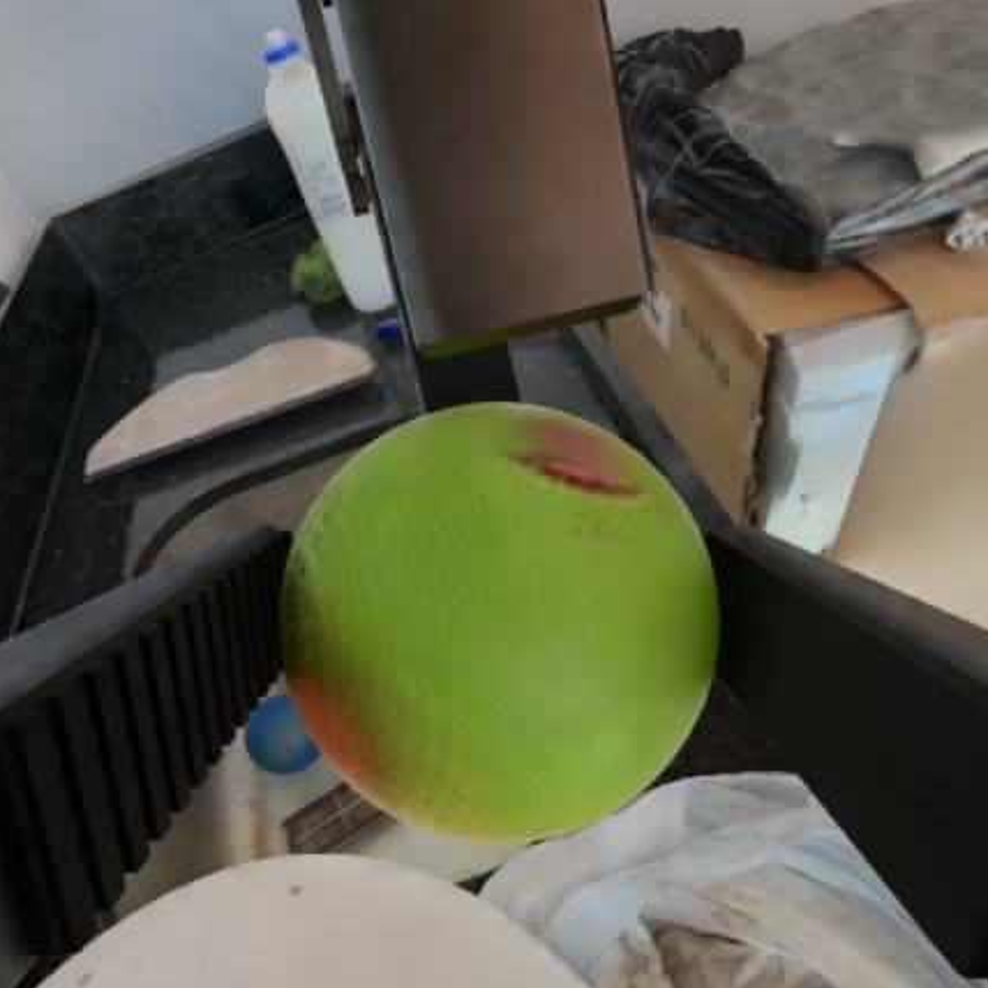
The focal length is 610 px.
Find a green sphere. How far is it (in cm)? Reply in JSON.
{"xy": [428, 640], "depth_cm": 7.0}
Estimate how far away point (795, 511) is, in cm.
72.5
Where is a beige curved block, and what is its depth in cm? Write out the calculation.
Position in the image: (296, 363)
Edges: (94, 444), (362, 347)
Size in pixels = sqrt((362 - 94)**2 + (444 - 347)**2) = 285 px
True size ~ 27.9 cm
Distance = focal length * true size / size in pixels = 610 * 27.9 / 285 = 59.7 cm
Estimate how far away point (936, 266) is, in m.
0.54
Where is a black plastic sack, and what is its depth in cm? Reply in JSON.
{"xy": [691, 185], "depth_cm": 61.5}
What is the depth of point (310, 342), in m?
0.60
